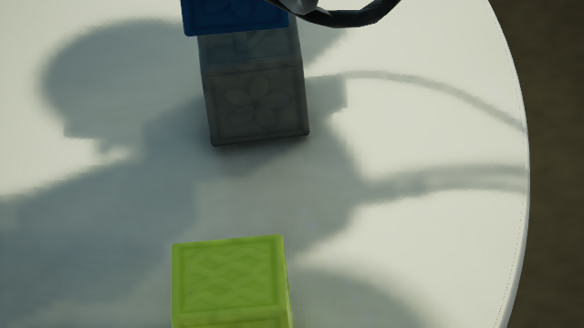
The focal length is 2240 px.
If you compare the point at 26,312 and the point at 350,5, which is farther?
the point at 350,5

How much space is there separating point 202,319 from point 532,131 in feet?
4.310

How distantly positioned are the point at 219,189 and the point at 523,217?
161 mm

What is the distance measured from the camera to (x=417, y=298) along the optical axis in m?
1.106

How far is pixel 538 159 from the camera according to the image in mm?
2274

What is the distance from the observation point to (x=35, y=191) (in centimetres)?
119.2

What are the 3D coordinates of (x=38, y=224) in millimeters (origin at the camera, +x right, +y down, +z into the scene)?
(-133, 32, 1172)

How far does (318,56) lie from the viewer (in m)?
1.261

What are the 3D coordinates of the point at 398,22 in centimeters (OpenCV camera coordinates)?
(6.1, -8.1, 127.8)

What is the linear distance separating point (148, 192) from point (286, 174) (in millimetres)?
74

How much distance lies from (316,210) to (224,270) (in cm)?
12.0

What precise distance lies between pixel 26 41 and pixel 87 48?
0.125 feet

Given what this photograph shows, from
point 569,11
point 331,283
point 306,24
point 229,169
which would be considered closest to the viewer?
point 331,283

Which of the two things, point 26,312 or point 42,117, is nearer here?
point 26,312

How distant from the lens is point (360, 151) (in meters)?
1.194

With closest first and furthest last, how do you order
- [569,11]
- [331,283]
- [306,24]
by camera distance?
[331,283] → [306,24] → [569,11]

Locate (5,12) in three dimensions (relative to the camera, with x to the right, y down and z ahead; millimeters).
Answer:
(-168, -89, 1318)

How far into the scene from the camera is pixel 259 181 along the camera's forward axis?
3.881ft

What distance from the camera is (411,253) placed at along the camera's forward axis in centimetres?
113.1

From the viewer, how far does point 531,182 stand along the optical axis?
2248mm

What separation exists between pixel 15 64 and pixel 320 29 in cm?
17.5

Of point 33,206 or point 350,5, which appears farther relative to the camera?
point 350,5

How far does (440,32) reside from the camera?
4.158 ft
